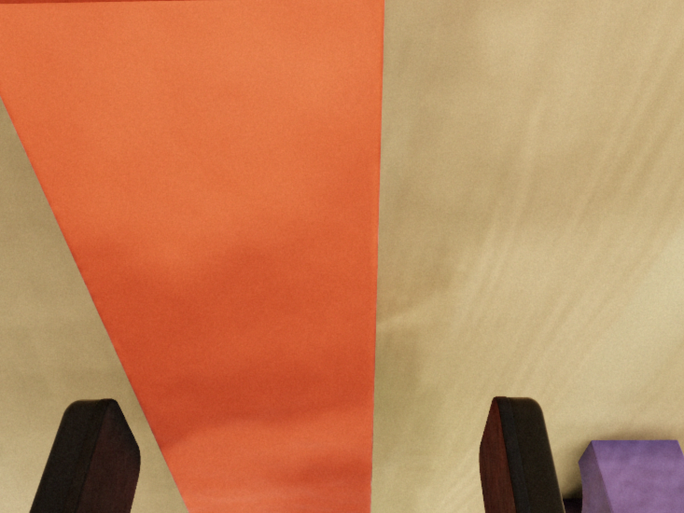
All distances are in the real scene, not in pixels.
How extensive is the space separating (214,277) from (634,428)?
0.768 ft

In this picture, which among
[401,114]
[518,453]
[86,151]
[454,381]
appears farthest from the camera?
[454,381]

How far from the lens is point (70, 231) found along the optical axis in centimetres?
7.6

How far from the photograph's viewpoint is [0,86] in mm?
63

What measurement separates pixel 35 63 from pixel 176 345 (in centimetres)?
4.4

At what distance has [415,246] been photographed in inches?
7.33

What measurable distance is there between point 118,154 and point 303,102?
0.020 metres

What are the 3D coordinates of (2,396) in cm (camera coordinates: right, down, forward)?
(-12.0, 4.9, 23.8)

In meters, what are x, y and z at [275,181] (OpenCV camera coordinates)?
(-0.007, -0.008, 0.071)

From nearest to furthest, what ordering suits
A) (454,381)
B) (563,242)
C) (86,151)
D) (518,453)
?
(86,151) < (518,453) < (563,242) < (454,381)

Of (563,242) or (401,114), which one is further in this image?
(563,242)

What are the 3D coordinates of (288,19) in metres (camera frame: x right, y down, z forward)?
(-0.005, -0.021, 0.058)

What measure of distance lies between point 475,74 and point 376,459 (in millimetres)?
183

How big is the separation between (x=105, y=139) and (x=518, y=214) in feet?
0.431

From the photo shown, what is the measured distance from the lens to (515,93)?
0.150m

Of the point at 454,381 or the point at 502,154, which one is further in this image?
the point at 454,381

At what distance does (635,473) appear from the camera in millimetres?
260

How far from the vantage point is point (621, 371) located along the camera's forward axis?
0.234 metres

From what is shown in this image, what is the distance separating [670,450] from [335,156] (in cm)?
25.5

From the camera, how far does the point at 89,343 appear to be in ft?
0.710

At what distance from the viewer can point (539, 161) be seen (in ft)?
0.540

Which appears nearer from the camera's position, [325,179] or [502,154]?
[325,179]

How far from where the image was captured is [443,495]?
1.004ft
